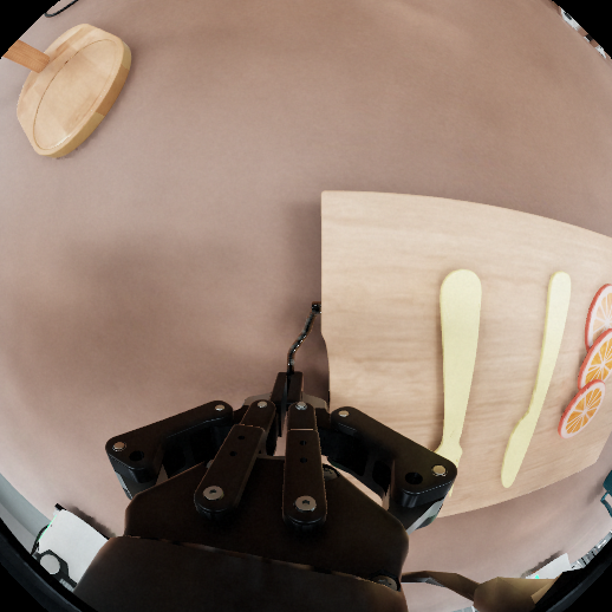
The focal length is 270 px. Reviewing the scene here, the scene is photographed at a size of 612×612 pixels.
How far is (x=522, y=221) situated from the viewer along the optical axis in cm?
11.5

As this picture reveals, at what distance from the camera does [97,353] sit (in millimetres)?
185

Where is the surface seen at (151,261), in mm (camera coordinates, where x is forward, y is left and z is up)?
(168, 108, 31)

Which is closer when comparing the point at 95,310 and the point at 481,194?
the point at 481,194

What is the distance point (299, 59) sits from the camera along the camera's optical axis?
0.14 meters

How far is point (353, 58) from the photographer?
0.13 meters

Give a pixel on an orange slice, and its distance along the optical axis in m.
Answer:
(599, 362), 0.116 m

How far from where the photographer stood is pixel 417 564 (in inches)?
9.14

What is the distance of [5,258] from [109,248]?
0.20 meters

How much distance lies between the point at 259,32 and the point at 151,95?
0.313ft

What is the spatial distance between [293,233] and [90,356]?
0.20 metres

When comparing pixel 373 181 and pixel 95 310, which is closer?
pixel 373 181

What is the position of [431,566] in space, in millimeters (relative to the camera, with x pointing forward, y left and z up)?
(235, -183, -377)

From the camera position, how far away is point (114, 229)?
165mm

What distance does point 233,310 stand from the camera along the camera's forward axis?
17.2cm

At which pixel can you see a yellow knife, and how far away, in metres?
[515,444], 0.139 metres

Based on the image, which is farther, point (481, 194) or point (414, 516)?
point (481, 194)

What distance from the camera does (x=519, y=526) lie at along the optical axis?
0.22m

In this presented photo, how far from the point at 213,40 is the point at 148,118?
8.2cm
